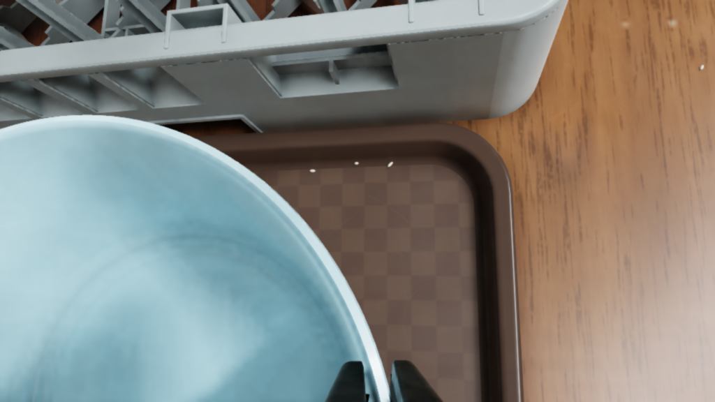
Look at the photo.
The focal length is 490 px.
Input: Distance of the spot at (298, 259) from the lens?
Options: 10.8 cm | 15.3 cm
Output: 10.8 cm
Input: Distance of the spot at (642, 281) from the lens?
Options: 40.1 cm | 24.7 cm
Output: 24.7 cm
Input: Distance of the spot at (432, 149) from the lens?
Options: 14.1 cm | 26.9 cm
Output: 26.9 cm
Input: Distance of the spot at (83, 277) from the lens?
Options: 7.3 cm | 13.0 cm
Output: 13.0 cm
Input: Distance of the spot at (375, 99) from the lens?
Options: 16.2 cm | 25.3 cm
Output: 25.3 cm
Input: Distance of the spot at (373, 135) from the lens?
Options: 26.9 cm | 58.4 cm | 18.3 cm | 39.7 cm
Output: 26.9 cm
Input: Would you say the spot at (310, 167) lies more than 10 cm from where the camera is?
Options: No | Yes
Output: Yes
